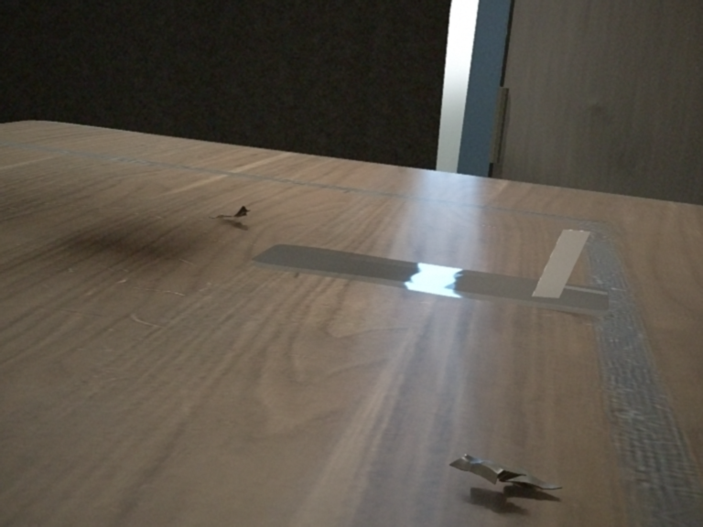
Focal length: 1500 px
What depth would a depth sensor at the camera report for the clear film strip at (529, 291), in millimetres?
It's roughly 642 mm from the lens.

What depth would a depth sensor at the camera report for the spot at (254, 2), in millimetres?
It's roughly 2368 mm from the lens.

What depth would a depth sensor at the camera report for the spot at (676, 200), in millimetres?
It's roughly 2375 mm from the lens.

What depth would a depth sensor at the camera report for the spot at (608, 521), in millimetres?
It's roughly 347 mm from the lens.

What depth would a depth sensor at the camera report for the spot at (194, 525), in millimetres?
It's roughly 312 mm from the lens.

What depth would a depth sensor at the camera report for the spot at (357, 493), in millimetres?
It's roughly 346 mm from the lens.

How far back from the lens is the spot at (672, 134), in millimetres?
Approximately 2362 mm.

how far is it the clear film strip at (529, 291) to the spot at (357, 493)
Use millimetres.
Straight line: 308 mm.

